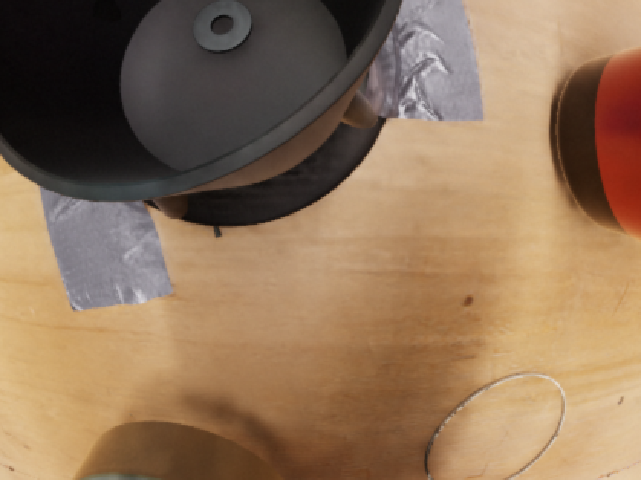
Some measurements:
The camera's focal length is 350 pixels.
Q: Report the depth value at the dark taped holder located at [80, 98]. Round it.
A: Roughly 7 cm from the viewpoint.
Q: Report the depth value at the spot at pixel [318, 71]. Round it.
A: Roughly 10 cm from the viewpoint.
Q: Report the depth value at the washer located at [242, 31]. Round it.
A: Roughly 9 cm from the viewpoint.
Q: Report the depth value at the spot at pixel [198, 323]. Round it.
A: Roughly 12 cm from the viewpoint.
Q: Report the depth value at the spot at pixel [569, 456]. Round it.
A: Roughly 15 cm from the viewpoint.
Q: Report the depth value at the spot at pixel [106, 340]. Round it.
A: Roughly 12 cm from the viewpoint.
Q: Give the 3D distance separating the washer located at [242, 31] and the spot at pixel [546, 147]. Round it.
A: My estimate is 11 cm.
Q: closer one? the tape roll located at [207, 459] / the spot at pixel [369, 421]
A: The nearer one is the tape roll located at [207, 459].
